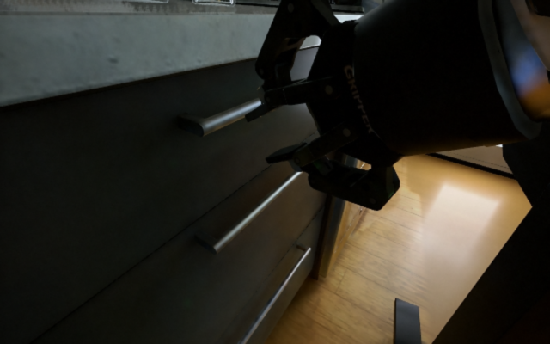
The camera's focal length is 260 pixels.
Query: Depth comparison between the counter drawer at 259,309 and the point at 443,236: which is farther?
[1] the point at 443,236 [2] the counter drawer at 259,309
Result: [1] the point at 443,236
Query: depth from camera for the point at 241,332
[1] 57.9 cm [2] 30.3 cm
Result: [1] 57.9 cm
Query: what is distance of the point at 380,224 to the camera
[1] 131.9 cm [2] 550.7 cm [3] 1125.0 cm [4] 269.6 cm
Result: [1] 131.9 cm
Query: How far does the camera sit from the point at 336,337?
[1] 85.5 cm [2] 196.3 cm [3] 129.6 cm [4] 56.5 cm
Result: [1] 85.5 cm
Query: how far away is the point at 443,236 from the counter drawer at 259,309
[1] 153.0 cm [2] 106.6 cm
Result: [2] 106.6 cm
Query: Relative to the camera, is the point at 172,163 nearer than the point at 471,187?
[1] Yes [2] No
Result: [1] Yes
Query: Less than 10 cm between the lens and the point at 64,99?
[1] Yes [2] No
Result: [2] No
